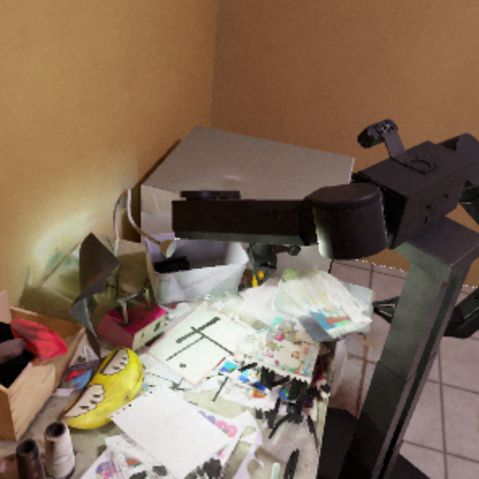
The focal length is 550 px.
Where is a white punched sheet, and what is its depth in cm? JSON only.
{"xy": [178, 445], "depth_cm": 106.1}
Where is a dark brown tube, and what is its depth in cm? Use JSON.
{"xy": [26, 463], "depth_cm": 93.6}
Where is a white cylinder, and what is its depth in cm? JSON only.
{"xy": [60, 460], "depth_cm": 99.0}
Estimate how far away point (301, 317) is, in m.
1.418
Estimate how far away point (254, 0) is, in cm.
251.3
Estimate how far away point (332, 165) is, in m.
2.115
